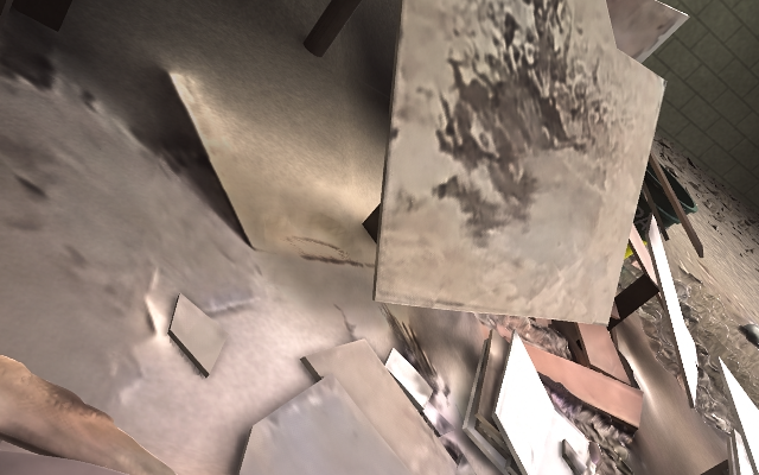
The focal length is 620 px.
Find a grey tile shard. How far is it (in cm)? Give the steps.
Pixel: (189, 320)
Opposite edges: (172, 316), (218, 356)
Size in pixels = √((218 − 172)² + (356 − 316)²) = 61 px
True size ≈ 6.9 cm
Distance = focal length × true size / size in pixels = 620 × 6.9 / 61 = 70.1 cm
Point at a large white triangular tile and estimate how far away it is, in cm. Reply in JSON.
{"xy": [747, 412], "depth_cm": 118.2}
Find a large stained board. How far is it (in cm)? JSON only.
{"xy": [518, 219], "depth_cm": 93.9}
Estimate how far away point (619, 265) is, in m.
1.10
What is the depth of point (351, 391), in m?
0.80
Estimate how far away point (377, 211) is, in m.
1.11
